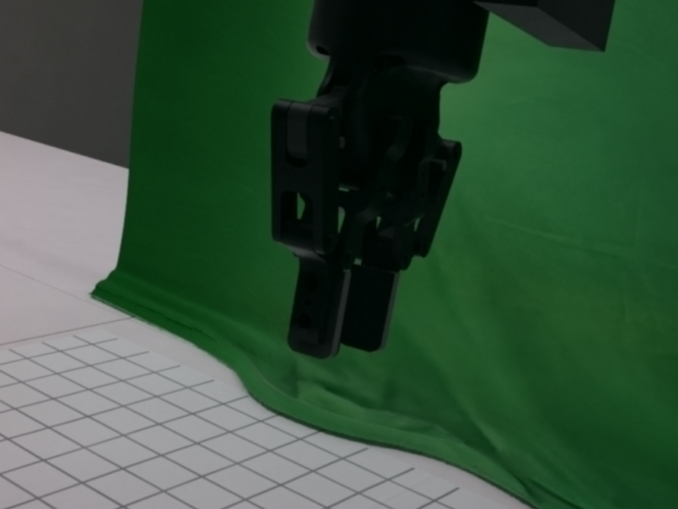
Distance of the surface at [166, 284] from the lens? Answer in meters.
The depth is 1.190 m.
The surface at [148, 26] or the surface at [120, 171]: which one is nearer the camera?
The surface at [148, 26] is nearer the lens.
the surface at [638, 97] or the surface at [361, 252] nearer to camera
That would be the surface at [361, 252].
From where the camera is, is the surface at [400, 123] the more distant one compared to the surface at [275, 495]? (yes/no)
no
